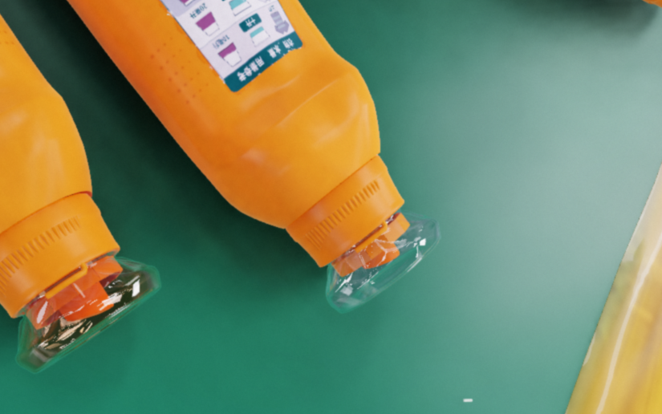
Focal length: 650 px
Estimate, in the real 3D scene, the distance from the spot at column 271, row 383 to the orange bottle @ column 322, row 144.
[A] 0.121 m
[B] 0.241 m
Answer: A
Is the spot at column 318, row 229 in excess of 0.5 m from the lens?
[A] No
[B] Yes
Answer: A
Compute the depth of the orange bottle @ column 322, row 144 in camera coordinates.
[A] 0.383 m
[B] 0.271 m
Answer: B
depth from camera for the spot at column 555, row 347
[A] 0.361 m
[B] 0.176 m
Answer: A
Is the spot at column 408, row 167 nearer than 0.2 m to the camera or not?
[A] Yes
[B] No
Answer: B
